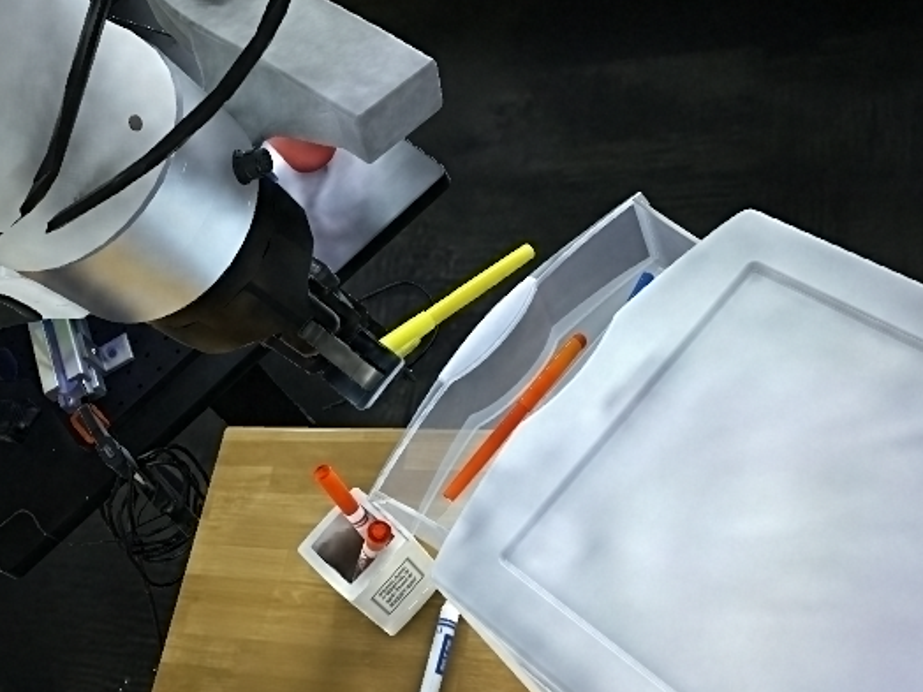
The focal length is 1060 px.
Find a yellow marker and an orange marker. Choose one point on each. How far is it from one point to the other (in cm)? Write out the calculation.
Yellow marker: pixel (472, 286), depth ≈ 56.9 cm
Orange marker: pixel (518, 414), depth ≈ 66.0 cm
Difference in the image plane ≈ 7.8 cm
Depth difference = 66.0 − 56.9 = 9.1 cm
Distance = √(difference in the image plane² + depth difference²) = √(7.8² + 9.1²) = 12.0 cm
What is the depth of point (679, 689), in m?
0.482
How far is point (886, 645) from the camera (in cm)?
46.2
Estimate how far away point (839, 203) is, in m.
1.797
